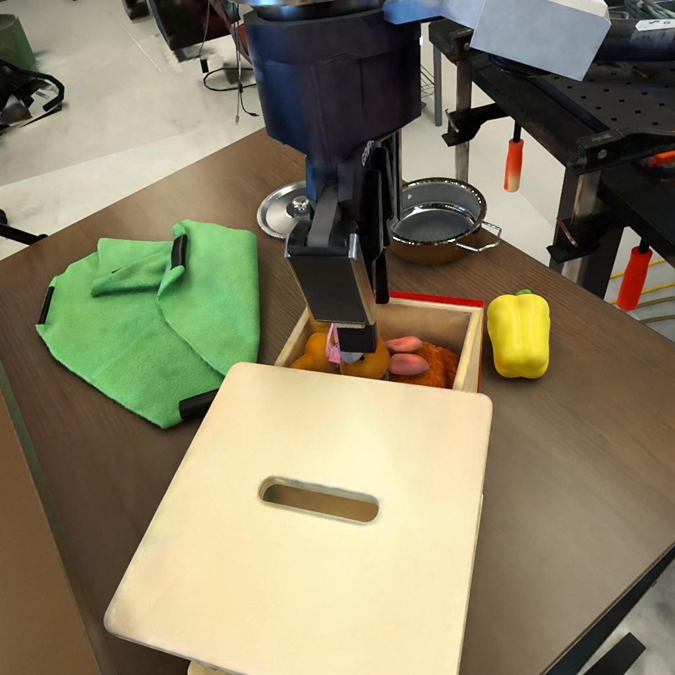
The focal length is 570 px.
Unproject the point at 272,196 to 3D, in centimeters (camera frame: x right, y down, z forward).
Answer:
(-7.1, -15.5, 62.3)

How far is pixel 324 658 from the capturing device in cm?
22.1

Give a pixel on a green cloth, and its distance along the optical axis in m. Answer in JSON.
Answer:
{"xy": [155, 312], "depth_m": 0.534}

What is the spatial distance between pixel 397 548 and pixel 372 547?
1.1 cm

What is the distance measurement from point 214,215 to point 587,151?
1.238 feet

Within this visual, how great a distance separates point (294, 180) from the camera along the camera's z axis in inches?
25.36

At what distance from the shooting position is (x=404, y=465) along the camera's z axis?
27.1 centimetres

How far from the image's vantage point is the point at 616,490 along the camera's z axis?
1.179ft

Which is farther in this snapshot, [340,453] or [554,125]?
[554,125]

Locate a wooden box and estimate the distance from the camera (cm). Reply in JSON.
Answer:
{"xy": [320, 432], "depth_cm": 29.1}

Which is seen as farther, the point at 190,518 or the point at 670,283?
the point at 670,283

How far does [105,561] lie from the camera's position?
384 millimetres

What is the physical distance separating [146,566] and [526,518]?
22.9 cm

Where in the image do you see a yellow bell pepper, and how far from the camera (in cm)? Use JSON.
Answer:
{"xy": [528, 327], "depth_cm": 40.4}

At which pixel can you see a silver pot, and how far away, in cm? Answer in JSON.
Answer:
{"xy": [442, 209], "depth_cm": 56.6}

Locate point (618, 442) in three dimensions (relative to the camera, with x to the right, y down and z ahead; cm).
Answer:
(18.8, 7.0, 37.9)

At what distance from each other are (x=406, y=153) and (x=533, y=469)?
1721 mm

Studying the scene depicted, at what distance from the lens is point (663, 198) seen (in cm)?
47.1

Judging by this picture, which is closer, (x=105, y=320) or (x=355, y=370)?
(x=355, y=370)

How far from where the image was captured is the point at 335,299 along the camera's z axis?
0.262 metres

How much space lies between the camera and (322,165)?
0.798 feet
